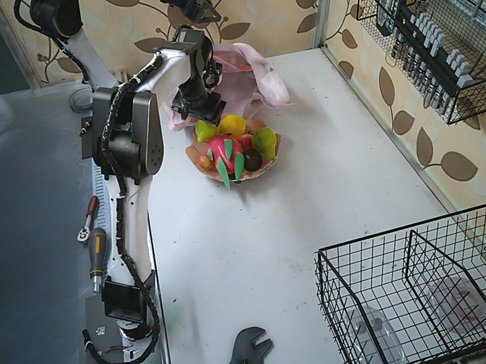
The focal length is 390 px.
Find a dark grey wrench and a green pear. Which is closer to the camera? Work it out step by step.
Dark grey wrench: pixel (248, 353), depth ~ 72.4 cm
Green pear: pixel (265, 135), depth ~ 98.3 cm
Depths: 72.4 < 98.3
Answer: dark grey wrench
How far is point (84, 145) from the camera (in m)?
1.11
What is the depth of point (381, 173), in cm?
101.7
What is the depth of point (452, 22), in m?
0.83
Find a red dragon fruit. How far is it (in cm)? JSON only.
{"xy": [228, 159], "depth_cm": 95.2}
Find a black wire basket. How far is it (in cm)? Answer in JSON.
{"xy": [472, 348], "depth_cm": 29.7}
